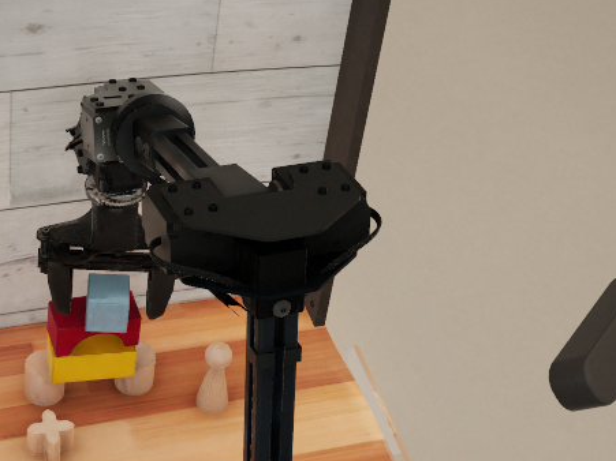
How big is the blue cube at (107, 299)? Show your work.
Actual size ≈ 4.1 cm
Edges: (107, 274), (107, 332)
Size in pixels = 332 − 274 = 58 px
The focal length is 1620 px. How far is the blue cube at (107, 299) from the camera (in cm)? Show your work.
Depth = focal length × actual size / size in pixels = 1620 × 4.1 / 58 = 114.5 cm
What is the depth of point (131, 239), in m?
1.08
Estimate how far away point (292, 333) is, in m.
0.77
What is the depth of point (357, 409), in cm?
123.3
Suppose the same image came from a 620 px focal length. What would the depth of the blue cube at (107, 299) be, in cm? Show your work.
Depth = focal length × actual size / size in pixels = 620 × 4.1 / 58 = 43.8 cm
